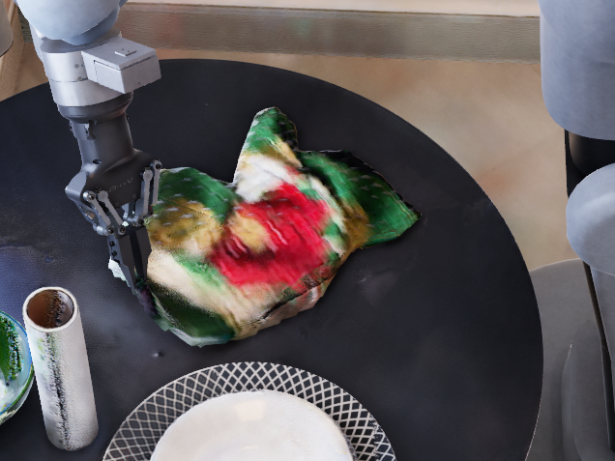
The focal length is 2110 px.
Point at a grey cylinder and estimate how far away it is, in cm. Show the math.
Pixel: (48, 337)
Endpoints: (34, 373), (87, 363)
Apparent size = √((87 - 34)² + (373 - 363)²) = 54 px
Actual size ≈ 4.8 cm
Depth = focal length × actual size / apparent size = 2110 × 4.8 / 54 = 187.6 cm
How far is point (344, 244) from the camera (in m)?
2.07
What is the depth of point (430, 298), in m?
2.03
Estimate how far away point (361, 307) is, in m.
2.03
